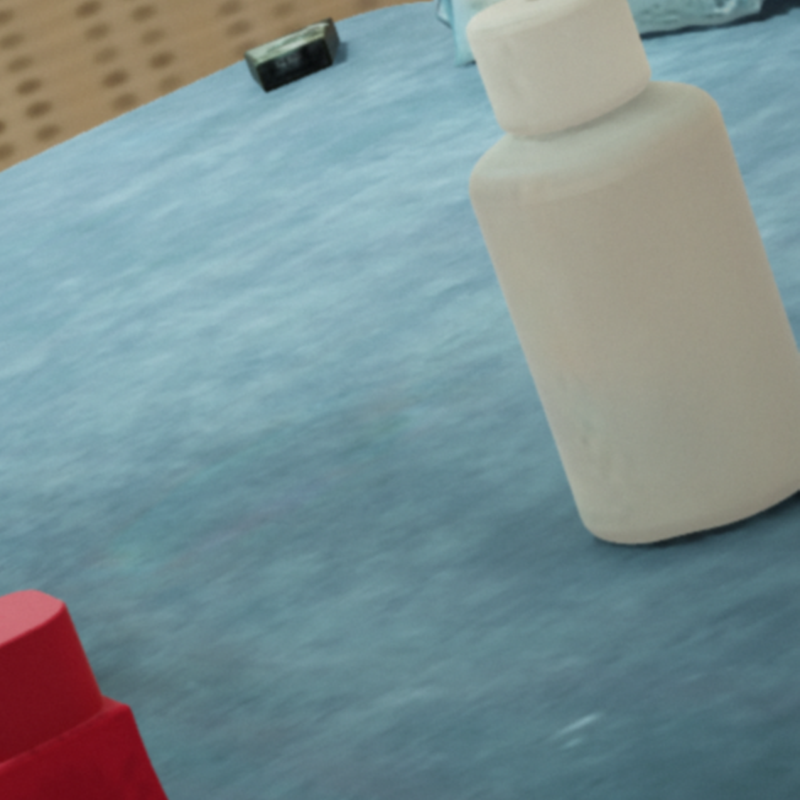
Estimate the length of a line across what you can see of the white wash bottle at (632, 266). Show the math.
Real size: about 8.4 cm
Opposite edges: (583, 123), (723, 524)
Apparent size = sqrt((723 - 583)^2 + (524 - 123)^2) = 425 px
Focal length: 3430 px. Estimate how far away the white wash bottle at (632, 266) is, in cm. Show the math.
Distance from the camera = focal length * real size / apparent size = 3430 * 8.4 / 425 = 67.8 cm
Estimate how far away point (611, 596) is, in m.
0.665
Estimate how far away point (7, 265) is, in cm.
121.4
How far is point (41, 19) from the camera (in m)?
1.610
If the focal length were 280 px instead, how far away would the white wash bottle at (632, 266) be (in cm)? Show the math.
Distance from the camera = focal length * real size / apparent size = 280 * 8.4 / 425 = 5.5 cm
